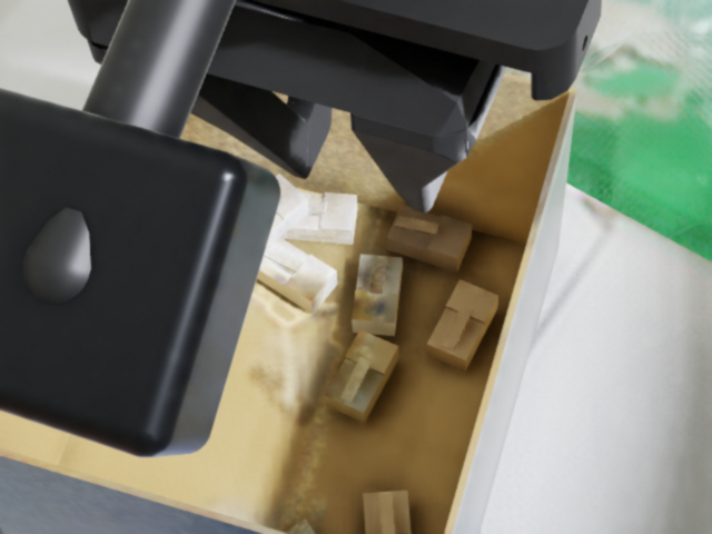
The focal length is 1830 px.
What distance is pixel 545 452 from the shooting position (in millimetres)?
489

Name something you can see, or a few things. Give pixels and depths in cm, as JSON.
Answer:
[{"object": "small tan block", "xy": [358, 363], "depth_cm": 48.8}, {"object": "small white block", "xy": [336, 227], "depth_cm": 51.0}]

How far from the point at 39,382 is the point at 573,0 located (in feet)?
0.315

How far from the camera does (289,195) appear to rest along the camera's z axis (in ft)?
1.662

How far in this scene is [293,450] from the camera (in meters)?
0.488

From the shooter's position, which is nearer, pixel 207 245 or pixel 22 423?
pixel 207 245

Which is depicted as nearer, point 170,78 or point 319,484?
point 170,78

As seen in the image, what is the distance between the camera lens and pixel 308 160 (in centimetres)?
37.7

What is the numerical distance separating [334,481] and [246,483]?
2.3cm

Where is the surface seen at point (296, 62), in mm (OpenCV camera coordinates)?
(-10, -33, 295)

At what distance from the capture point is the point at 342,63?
29.1cm

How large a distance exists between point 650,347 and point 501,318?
41 millimetres

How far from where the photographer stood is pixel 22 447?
45.4cm

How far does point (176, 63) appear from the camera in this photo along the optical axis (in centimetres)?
24.9

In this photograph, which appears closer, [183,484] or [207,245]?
[207,245]

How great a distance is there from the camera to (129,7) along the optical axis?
25.3 cm

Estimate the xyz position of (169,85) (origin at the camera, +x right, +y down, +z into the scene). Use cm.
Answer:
(-2.5, -2.5, 24.9)

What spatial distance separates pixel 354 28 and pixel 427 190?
6.4 cm
